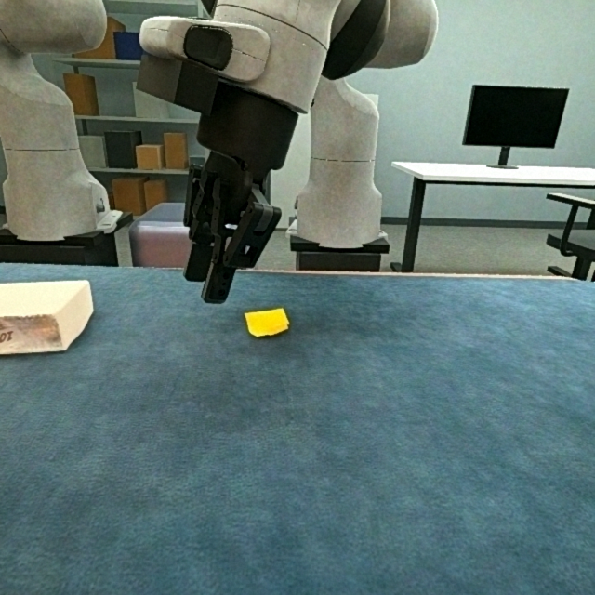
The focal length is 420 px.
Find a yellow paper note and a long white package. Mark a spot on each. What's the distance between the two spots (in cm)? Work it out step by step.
Yellow paper note: pixel (272, 323), depth: about 46.5 cm
Long white package: pixel (37, 319), depth: about 37.7 cm
Gap in the image plane: about 20.5 cm
Depth gap = 46.5 - 37.7 = 8.8 cm
Total distance = sqrt(gap in the image plane^2 + depth gap^2) = sqrt(20.5^2 + 8.8^2) = 22.3 cm
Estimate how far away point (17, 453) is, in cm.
27.7
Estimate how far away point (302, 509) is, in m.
0.245
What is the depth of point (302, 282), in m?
0.586
